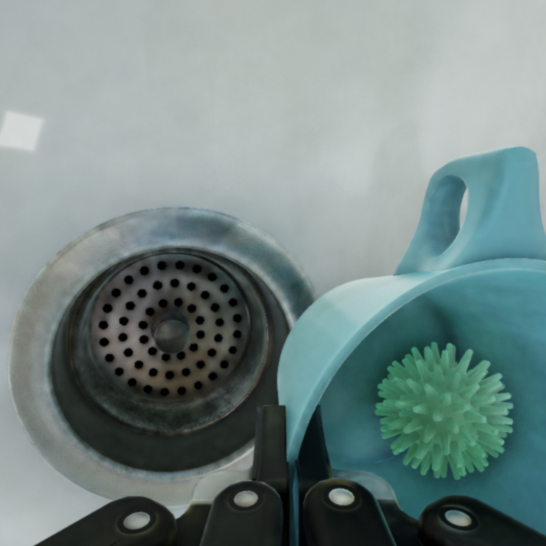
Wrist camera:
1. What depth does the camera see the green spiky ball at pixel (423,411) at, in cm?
About 16.7 centimeters.
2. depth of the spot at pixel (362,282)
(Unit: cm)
About 17.0 centimeters.
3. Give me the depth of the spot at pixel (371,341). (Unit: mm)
About 190 millimeters.
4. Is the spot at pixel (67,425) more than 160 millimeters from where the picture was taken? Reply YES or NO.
YES.
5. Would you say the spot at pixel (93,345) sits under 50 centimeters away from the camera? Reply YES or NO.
YES.
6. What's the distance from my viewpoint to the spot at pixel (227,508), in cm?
About 10.1 centimeters.
